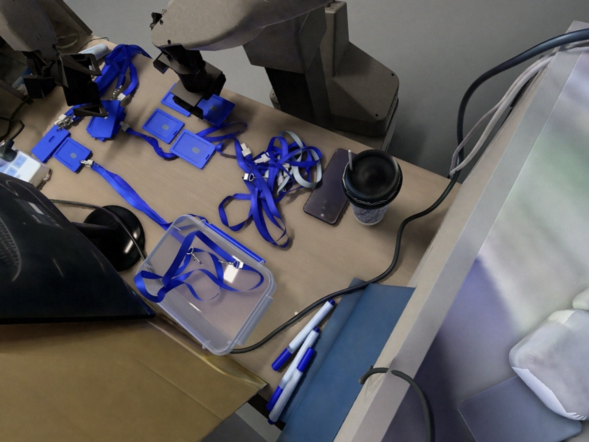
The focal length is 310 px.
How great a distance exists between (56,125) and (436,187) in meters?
1.00

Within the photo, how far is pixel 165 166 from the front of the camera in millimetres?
781

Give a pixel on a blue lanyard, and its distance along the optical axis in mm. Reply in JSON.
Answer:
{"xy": [239, 156], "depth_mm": 726}

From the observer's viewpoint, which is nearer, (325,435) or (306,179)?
(325,435)

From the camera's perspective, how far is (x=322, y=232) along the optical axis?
639mm

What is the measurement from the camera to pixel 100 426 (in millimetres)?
300

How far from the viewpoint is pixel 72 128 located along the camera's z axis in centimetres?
89.7

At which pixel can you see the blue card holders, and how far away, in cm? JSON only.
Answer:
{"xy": [68, 152], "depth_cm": 85.9}

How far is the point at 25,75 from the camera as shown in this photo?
2.147ft

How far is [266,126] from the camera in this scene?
2.462 feet

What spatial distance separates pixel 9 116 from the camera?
97.7 cm

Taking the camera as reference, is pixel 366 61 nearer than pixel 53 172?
No

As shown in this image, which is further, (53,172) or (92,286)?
(53,172)

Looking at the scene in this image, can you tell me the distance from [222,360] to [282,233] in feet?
0.88

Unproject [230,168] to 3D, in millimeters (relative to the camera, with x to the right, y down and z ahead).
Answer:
(-150, -123, 736)

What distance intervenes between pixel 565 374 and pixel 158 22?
648 millimetres

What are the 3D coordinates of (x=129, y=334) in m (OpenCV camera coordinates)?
(-0.271, 0.185, 0.511)

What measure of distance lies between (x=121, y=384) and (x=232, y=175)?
0.47m

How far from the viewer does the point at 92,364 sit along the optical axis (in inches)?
15.46
